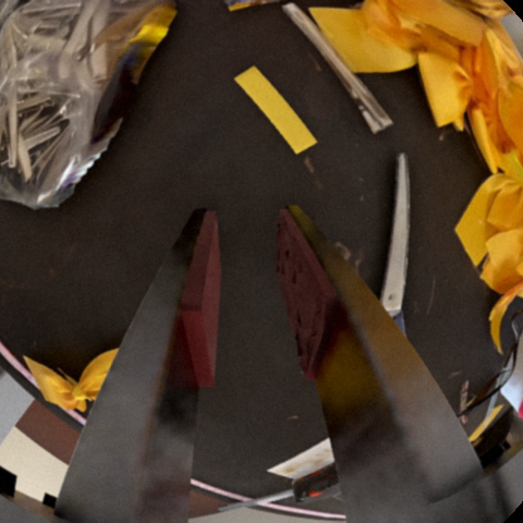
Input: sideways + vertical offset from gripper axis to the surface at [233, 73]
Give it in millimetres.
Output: 4 millimetres left and 59 millimetres up
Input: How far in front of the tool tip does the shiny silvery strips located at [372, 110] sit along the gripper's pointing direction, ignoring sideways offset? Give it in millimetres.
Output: 37 millimetres
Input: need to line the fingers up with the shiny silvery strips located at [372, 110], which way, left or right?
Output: Right
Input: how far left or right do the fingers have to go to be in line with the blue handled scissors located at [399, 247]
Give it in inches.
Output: 2.9 inches right
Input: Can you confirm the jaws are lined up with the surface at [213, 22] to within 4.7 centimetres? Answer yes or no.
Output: No
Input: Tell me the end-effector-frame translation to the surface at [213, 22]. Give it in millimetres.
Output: 13 millimetres left, 87 millimetres up and 52 millimetres forward
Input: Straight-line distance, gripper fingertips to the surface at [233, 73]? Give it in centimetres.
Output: 7.5 centimetres
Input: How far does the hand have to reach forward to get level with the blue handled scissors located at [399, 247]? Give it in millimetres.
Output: 22 millimetres
